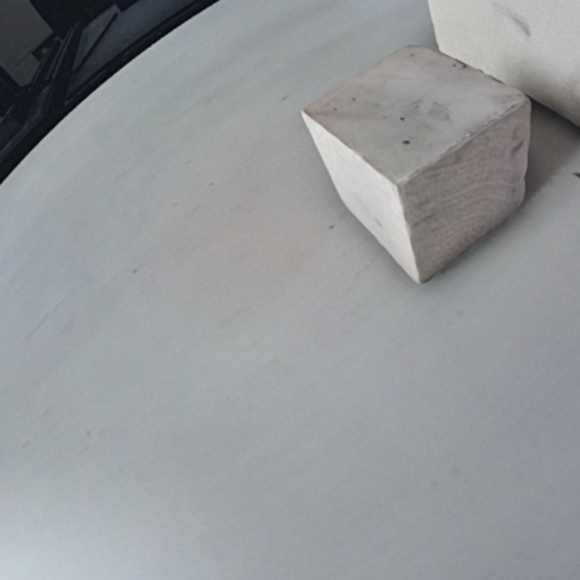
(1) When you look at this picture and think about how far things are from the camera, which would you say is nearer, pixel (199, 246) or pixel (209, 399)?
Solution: Pixel (209, 399).
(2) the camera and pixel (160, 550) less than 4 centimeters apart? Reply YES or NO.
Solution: NO.
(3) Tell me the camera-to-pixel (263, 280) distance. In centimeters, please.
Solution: Around 12.1 centimeters.
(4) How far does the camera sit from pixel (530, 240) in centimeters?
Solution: Around 9.0 centimeters.
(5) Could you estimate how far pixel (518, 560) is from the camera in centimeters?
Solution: Around 5.9 centimeters.
